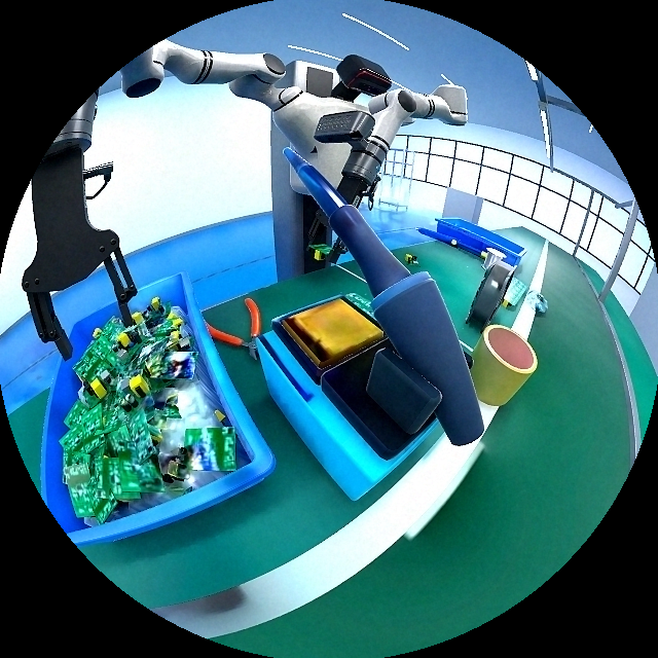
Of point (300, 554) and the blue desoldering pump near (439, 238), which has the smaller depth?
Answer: Point (300, 554) is closer to the camera.
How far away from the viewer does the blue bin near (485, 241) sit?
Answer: Looks like 617 millimeters.
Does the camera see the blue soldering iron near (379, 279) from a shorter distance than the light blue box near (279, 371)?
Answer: yes
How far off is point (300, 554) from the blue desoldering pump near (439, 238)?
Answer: Straight line: 916 millimeters.
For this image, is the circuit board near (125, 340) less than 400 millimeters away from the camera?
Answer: yes
